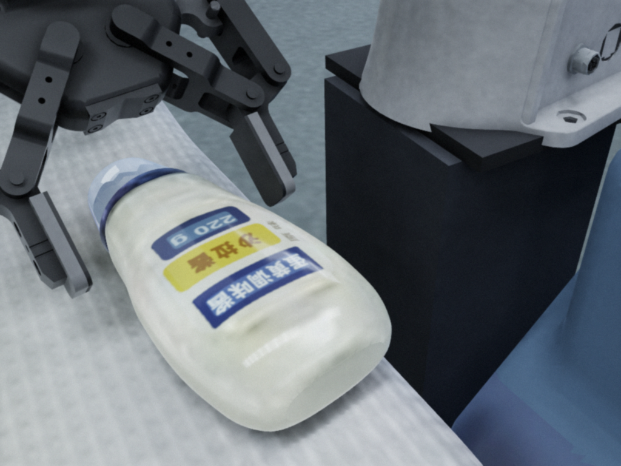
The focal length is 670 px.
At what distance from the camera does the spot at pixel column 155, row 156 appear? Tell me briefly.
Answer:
About 0.391 m from the camera.
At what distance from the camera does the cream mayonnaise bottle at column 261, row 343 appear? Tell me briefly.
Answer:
About 0.212 m from the camera.
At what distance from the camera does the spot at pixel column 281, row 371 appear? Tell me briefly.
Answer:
About 0.210 m from the camera.
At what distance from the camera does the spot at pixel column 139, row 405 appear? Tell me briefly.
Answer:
About 0.246 m from the camera.
